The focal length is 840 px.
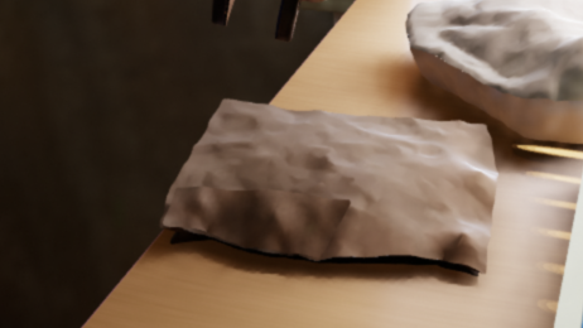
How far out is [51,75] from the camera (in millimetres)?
1059

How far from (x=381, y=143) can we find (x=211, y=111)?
1.862ft

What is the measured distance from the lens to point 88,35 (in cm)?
100.8

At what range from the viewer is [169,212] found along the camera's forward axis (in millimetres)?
415

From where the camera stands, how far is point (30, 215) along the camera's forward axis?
3.947ft

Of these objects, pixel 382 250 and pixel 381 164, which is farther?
pixel 381 164

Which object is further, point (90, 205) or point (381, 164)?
point (90, 205)

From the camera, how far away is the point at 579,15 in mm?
544

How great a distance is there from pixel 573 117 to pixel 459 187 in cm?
9.4

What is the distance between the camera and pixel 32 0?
1.011 m

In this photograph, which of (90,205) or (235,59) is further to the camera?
(90,205)

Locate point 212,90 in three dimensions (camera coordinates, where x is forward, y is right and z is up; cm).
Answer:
(98.6, -9.3, 8.7)

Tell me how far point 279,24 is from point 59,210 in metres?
0.882

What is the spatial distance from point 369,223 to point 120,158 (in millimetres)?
734

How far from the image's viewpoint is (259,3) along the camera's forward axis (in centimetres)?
90.7

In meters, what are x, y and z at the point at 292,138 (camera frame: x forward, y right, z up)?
(0.458, 0.000, 0.014)

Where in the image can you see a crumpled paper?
(331, 159)

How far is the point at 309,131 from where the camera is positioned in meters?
0.464
